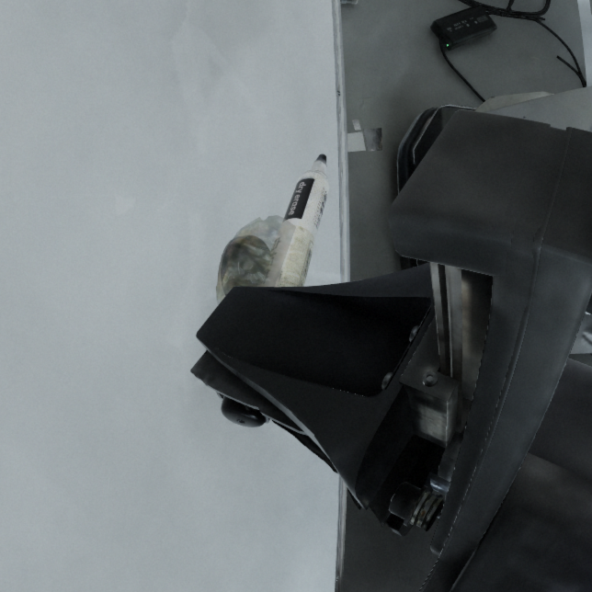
Could you figure out which of the charger @ (461, 23) and the whiteboard marker @ (278, 242) is farther away? Use a full sentence.

Ranking the charger @ (461, 23) and the whiteboard marker @ (278, 242) by depth, the farther comes out as the charger.

Could you figure out which of the spot at pixel (573, 464) and the spot at pixel (273, 529) is farther away? Use a full sentence.

Ranking the spot at pixel (573, 464) and the spot at pixel (273, 529) by depth, the farther comes out as the spot at pixel (273, 529).

Could you figure out which of the spot at pixel (260, 142) and the spot at pixel (357, 43) is farther away? Use a full sentence.

Ranking the spot at pixel (260, 142) and the spot at pixel (357, 43) by depth, the farther comes out as the spot at pixel (357, 43).

Could you figure out which of the spot at pixel (47, 299) and the spot at pixel (386, 504) is farther away? Use a full sentence.

Ranking the spot at pixel (47, 299) and the spot at pixel (386, 504) by depth, the farther comes out as the spot at pixel (47, 299).

